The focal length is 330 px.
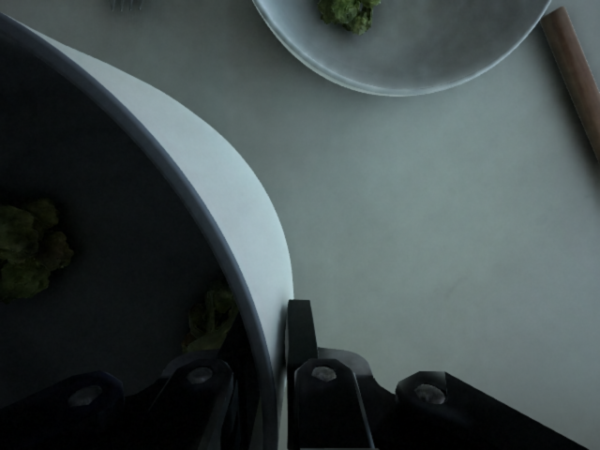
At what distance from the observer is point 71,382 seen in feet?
0.200

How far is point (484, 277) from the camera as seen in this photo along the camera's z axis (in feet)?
0.831

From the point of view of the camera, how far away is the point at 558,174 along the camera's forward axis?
0.247 metres

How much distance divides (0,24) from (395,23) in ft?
0.697

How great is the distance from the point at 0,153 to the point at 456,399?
8.70 inches

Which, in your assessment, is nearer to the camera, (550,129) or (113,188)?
(113,188)

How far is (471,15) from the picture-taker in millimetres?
208

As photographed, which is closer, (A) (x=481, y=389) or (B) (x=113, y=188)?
(B) (x=113, y=188)

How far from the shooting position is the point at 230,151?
122 millimetres

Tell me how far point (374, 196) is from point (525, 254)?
126mm

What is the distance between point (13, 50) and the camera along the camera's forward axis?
0.108m

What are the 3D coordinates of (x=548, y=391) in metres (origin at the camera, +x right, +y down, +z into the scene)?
(0.202, 0.135, 0.271)

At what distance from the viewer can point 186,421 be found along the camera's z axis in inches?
2.03

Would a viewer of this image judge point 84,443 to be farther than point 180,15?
No

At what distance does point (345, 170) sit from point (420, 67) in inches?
3.07

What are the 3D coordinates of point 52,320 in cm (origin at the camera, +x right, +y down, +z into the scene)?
(-14.0, 5.4, 19.0)

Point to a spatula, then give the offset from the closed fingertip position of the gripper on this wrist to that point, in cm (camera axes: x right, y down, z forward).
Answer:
(577, 80), offset (19.5, -13.2, 11.7)

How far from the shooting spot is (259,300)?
0.246 feet
